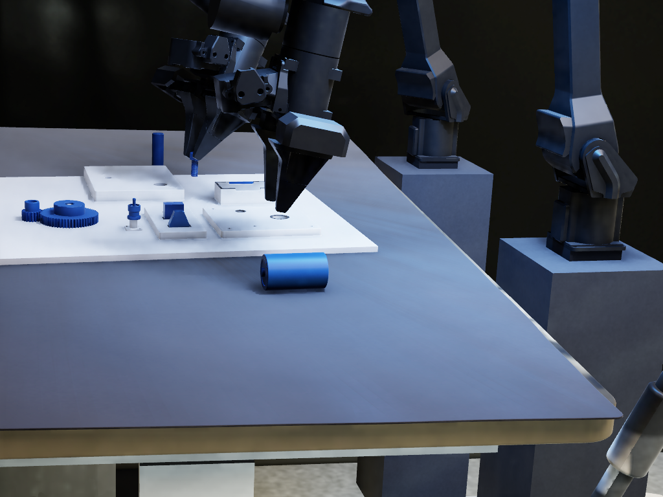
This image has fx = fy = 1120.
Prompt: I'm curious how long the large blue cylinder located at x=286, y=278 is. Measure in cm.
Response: 6

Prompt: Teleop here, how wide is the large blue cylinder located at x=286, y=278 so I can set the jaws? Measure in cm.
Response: 3

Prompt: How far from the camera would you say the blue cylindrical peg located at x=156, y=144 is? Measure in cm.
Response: 154

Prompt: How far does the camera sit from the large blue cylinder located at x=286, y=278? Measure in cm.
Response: 103

